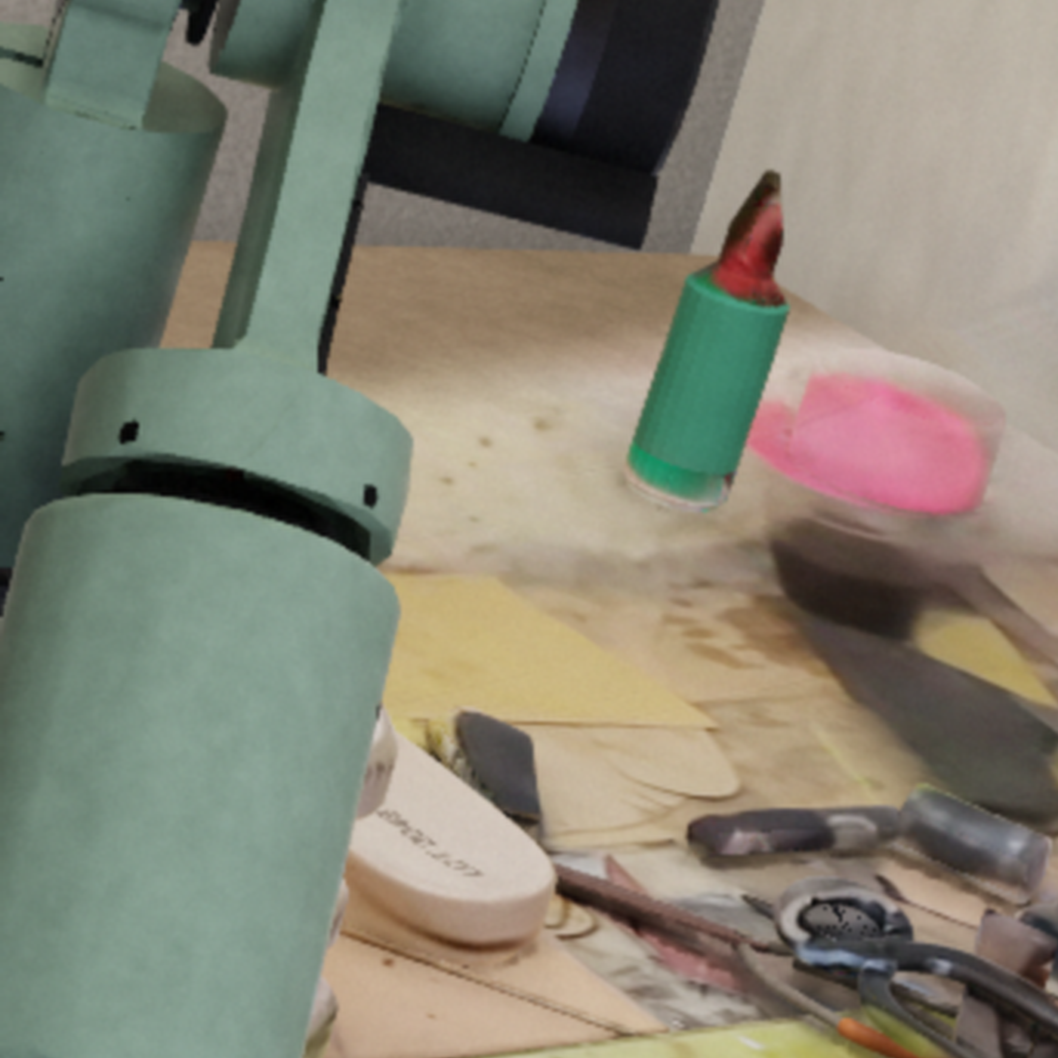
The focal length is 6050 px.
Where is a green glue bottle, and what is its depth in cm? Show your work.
Position in the image: (689, 402)
Edges: (667, 505), (762, 222)
Size in the image = √((762 − 667)² + (505 − 222)²) = 299 px
Real size ≈ 11.7 cm
Distance = focal length × real size ÷ size in the image = 6050 × 11.7 ÷ 299 = 236.7 cm
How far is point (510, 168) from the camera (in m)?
1.007
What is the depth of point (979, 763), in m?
2.191
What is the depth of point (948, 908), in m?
2.047
